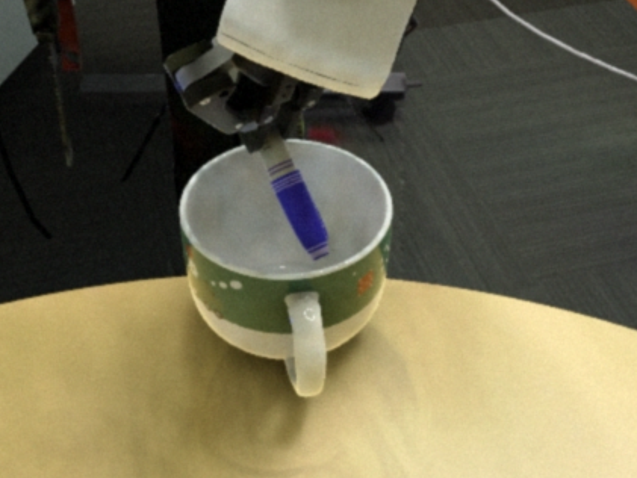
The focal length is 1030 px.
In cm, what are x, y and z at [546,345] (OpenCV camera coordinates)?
(13.7, 6.4, 62.1)

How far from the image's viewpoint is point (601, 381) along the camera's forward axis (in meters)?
0.60

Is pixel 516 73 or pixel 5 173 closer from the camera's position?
pixel 5 173

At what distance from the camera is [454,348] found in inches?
24.34

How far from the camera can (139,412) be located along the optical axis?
58.1cm

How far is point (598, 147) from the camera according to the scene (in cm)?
195.2

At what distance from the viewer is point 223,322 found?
0.58 metres

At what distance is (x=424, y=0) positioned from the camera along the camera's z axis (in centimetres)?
235.2

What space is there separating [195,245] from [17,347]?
5.68 inches

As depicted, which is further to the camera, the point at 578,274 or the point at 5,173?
the point at 5,173

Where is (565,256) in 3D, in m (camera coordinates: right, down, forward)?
(0.413, 0.029, 1.731)

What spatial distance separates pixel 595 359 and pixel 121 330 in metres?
0.28

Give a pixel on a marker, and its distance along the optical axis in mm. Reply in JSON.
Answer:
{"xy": [274, 156], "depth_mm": 573}

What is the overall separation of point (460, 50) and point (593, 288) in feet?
2.37

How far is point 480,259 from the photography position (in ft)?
5.66

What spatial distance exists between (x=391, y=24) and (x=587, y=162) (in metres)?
1.62

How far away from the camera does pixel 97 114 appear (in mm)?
2011

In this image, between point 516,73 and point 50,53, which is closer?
point 50,53
